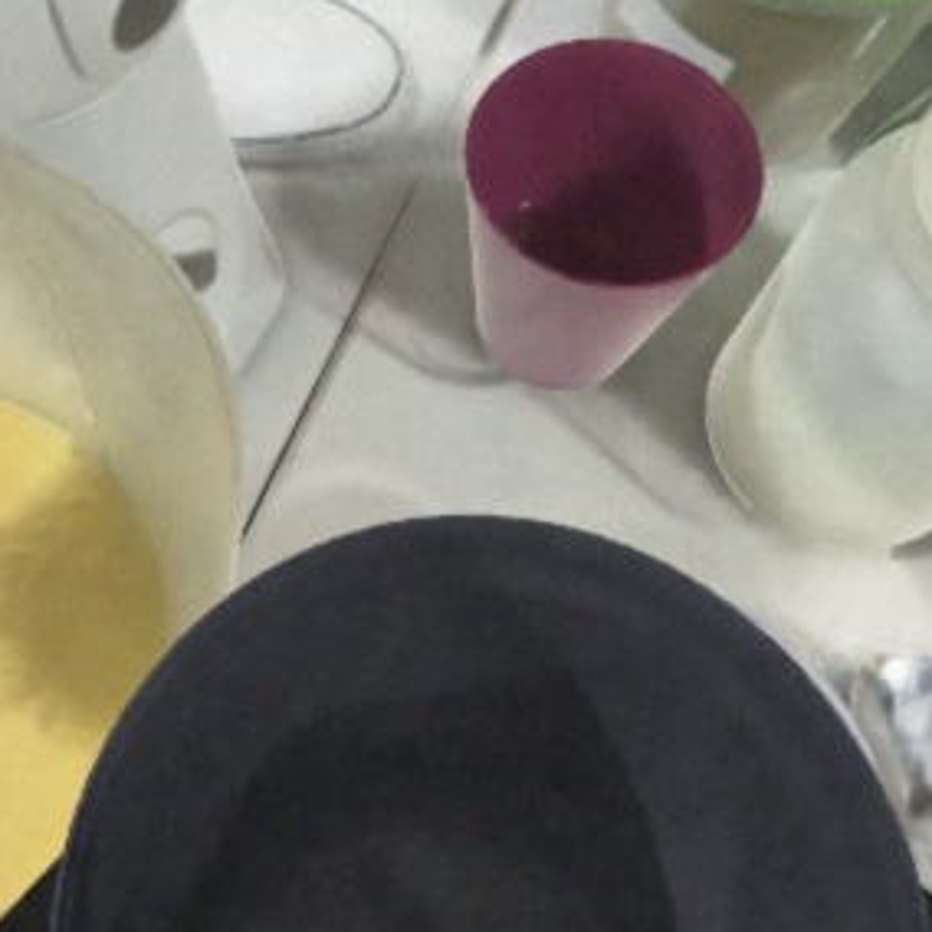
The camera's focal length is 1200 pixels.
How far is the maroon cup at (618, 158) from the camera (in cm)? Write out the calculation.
Real size ≈ 10.3 cm
Endpoints: (476, 307), (705, 68)
Apparent size = √((705 - 476)² + (307 - 68)²) = 331 px
Distance = focal length × real size / apparent size = 1200 × 10.3 / 331 = 37.3 cm
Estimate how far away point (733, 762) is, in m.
0.133
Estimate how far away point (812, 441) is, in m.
0.365
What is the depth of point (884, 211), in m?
0.312
